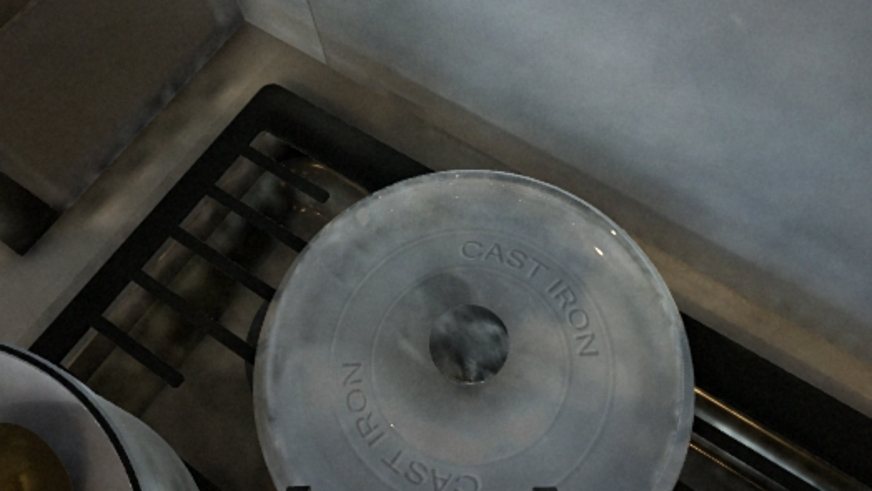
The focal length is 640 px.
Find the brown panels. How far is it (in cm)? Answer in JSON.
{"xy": [100, 19], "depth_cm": 40.5}
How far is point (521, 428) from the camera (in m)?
0.33
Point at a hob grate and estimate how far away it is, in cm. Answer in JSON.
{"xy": [829, 430], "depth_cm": 34.1}
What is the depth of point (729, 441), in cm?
34.1
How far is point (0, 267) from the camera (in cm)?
45.1
